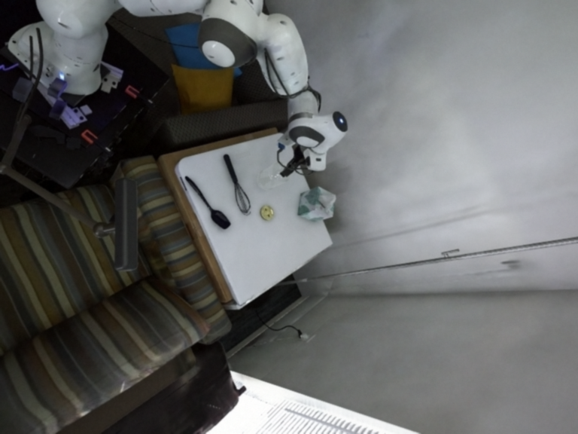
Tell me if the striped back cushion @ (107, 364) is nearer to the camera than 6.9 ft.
yes
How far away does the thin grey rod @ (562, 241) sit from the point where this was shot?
2.8 ft
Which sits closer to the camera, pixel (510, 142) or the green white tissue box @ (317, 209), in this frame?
pixel (510, 142)
